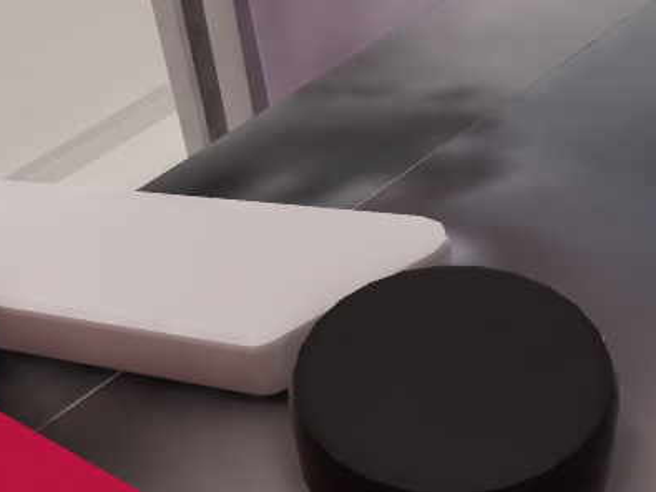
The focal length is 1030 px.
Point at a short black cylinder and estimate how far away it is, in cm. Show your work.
Location: (489, 462)
Edge pixels: (291, 420), (617, 420)
Span in pixels = 617 - 291 = 326 px
True span ≈ 4.3 cm
Distance from the camera = focal length · true span / span in pixels = 1030 · 4.3 / 326 = 13.6 cm
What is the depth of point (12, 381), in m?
0.187
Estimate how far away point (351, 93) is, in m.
0.237
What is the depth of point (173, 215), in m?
0.192
